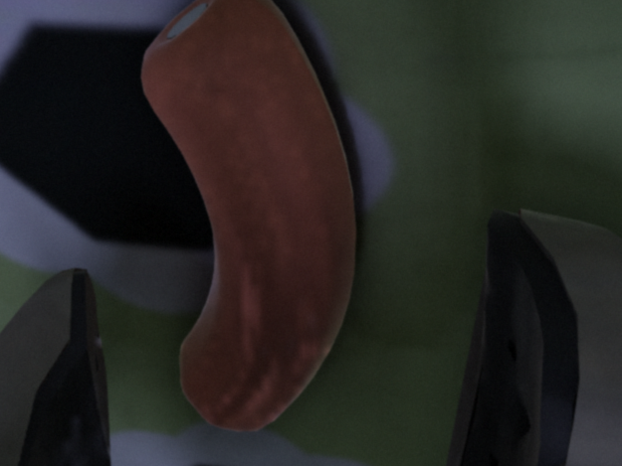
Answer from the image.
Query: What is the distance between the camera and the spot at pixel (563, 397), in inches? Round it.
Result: About 3 in.
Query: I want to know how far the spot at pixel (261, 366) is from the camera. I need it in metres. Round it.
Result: Roughly 0.13 m from the viewpoint.
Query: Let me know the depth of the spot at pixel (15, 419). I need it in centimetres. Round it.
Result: 10 cm or so.
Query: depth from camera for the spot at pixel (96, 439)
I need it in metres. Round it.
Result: Looks like 0.11 m.
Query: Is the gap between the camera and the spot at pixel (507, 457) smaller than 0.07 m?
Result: no
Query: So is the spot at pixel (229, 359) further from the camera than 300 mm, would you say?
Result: no
